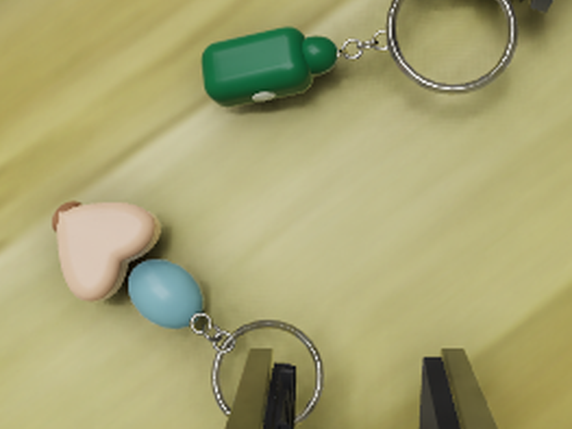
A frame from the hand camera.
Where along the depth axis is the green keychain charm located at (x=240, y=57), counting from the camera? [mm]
155 mm
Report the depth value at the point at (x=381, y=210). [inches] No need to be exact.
6 in
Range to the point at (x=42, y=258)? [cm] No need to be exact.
16 cm
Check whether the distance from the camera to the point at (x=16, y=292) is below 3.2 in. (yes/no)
no
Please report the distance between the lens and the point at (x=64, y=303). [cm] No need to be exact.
16 cm
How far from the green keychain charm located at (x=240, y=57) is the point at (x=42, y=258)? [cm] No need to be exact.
6 cm
